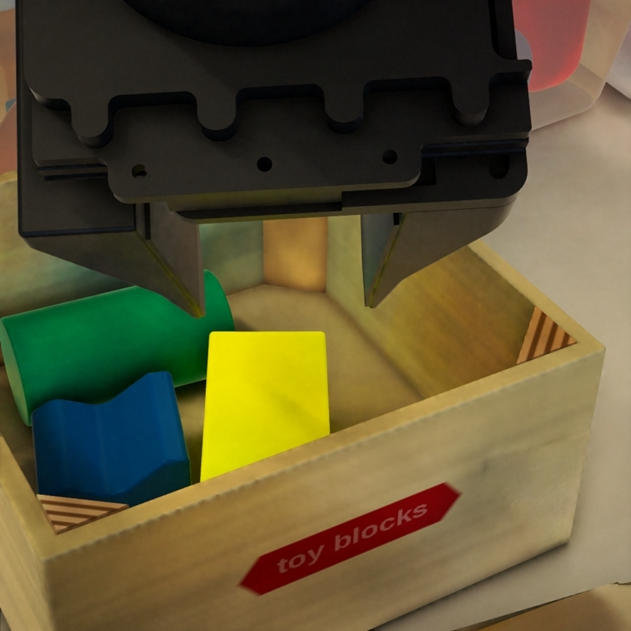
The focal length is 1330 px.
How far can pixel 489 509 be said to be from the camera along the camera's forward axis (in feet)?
0.991

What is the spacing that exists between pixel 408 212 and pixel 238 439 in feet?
0.316

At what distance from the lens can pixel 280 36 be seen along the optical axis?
0.207 meters

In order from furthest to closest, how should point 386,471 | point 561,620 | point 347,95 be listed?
point 386,471
point 561,620
point 347,95

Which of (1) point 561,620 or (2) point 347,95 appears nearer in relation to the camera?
(2) point 347,95

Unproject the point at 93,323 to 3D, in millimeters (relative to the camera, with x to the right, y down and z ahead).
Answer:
(-57, 2, 343)

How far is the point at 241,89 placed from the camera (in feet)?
0.684

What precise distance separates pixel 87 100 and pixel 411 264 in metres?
0.082

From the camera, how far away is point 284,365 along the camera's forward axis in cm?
32.6

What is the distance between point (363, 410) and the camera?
1.181 feet

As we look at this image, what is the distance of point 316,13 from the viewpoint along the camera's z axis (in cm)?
20.3

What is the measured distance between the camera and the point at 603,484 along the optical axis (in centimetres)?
34.4

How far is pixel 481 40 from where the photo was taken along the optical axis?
210 mm

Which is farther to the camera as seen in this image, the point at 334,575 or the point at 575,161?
the point at 575,161

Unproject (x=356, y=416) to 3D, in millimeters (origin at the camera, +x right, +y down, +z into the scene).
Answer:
(11, 27, 358)

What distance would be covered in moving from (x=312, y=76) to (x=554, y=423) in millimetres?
120

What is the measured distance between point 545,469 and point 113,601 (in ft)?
0.347

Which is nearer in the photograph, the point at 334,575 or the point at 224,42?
the point at 224,42

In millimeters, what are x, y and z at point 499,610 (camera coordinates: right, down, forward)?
(43, 69, 311)

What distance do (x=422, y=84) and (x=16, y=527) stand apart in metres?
0.114

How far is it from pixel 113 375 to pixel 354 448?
3.88 inches

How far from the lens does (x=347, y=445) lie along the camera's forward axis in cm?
26.5

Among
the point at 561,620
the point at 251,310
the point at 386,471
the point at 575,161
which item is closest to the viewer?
the point at 561,620
